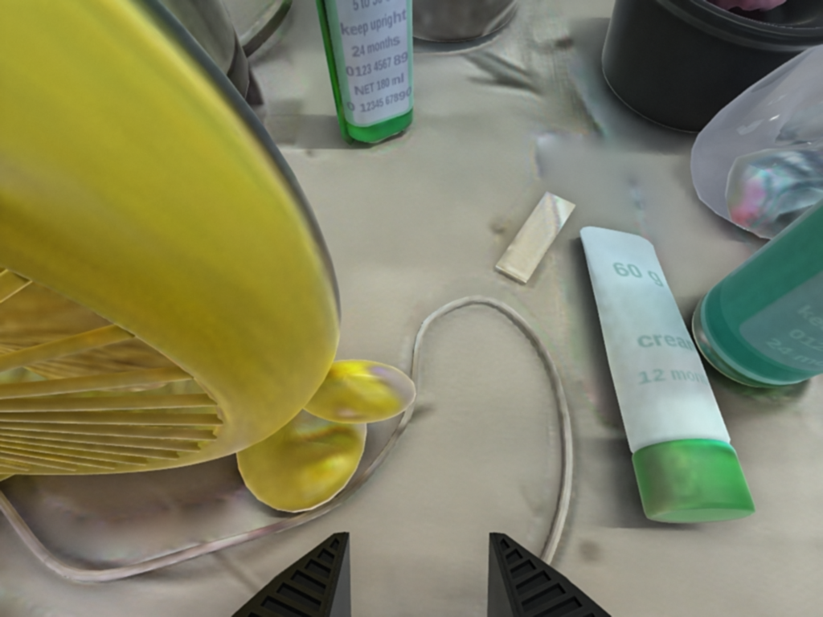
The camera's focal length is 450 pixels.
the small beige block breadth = 1.7 cm
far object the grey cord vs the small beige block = the small beige block
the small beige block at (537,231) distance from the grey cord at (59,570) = 24.1 cm
